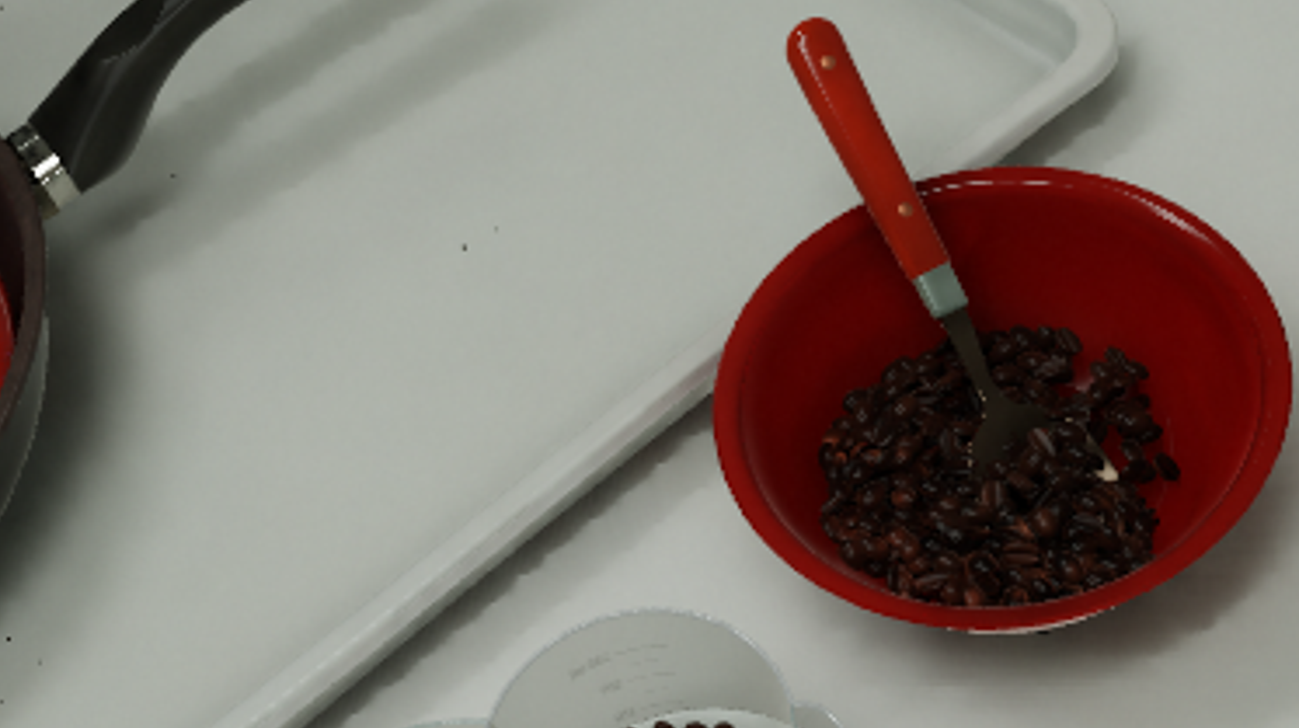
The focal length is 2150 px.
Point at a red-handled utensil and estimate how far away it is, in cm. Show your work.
Location: (820, 43)
Opposite edges: (823, 17), (1009, 442)
Span in pixels = sqrt((1009 - 823)^2 + (442 - 17)^2) = 464 px
Physical span: about 14.1 cm
Distance = focal length * physical span / span in pixels = 2150 * 14.1 / 464 = 65.3 cm
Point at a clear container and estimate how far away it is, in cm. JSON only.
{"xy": [632, 670], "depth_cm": 58.0}
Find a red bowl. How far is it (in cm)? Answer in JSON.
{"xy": [823, 329], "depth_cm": 66.9}
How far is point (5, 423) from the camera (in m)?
0.686
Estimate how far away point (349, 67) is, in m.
0.834
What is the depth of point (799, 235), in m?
0.735
